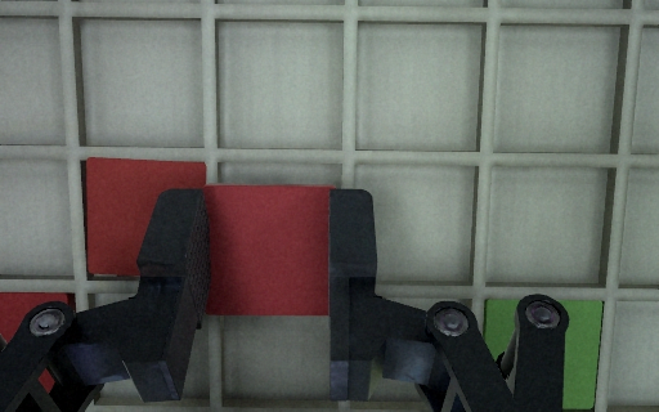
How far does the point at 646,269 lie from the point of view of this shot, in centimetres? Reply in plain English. The depth of the point at 646,269 is 12.6 centimetres.
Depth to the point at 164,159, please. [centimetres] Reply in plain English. Along the camera's viewing axis, the point at 164,159 is 11.9 centimetres out.
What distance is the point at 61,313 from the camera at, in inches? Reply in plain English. From the viewpoint of this photo, the point at 61,313 is 3.2 inches away.
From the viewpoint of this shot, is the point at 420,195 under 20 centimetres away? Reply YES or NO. YES
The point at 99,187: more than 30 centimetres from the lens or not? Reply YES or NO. NO
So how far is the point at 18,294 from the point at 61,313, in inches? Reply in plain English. The point at 61,313 lies at a distance from the point at 18,294 of about 2.0 inches.
